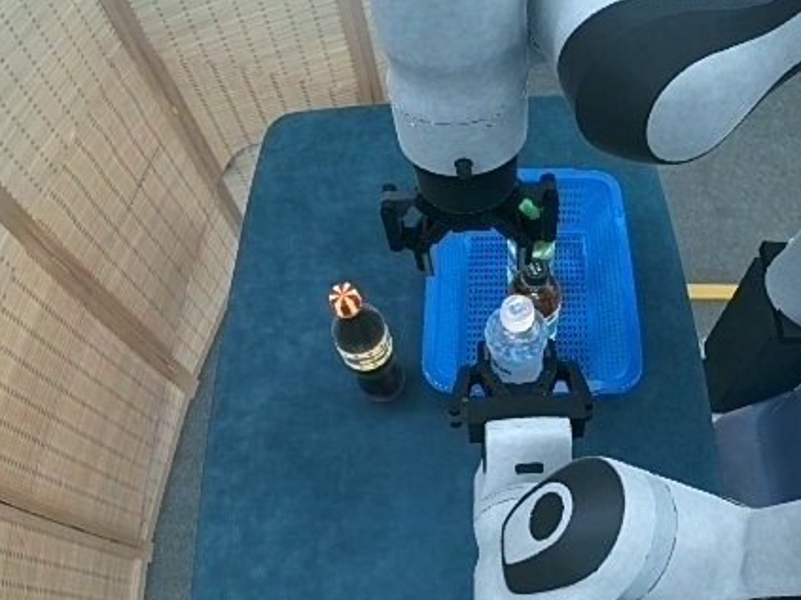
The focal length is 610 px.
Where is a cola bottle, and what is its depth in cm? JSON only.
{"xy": [370, 351], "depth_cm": 68.7}
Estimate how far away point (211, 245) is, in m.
1.712
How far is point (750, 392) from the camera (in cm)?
101.0
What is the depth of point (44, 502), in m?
1.122
